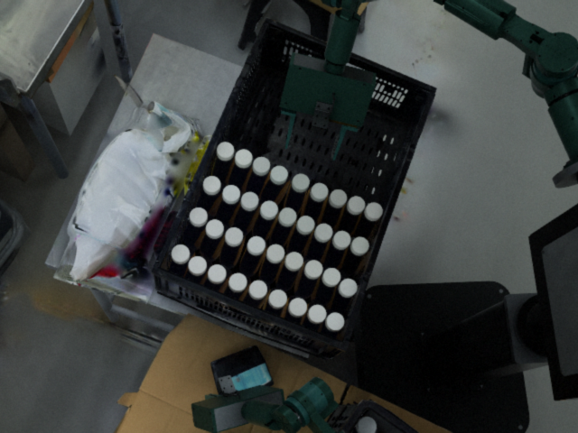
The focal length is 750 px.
[request] Which one is closer to the lens, the point at 155,48 or the white plastic bag @ 130,208, in this image? Answer in JSON.
[reply] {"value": "white plastic bag @ 130,208"}
[request] The point at 2,199 farther than the point at 463,342 by? (Unit: centimeters) Answer in JSON.
[reply] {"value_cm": 59}
[request] Tell me how far it is between the point at 409,158 and the white plastic bag @ 130,208. (Unit: centimeters) Answer in JSON.
[reply] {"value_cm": 60}
[request] Which one is deeper in the image, the point at 565,50 or the point at 409,158? Answer in JSON.
[reply] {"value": "point at 409,158"}
[request] the depth at the point at 256,163? (Unit: centimeters) Answer in JSON.
[reply] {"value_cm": 159}
[request] How far back from the lens is the point at 143,82? (Unit: centimeters) Answer in JSON.
[reply] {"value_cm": 181}
[request] I want to know how far the point at 463,342 is from the point at 143,82. (Unit: centimeters) Answer in JSON.
[reply] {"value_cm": 102}
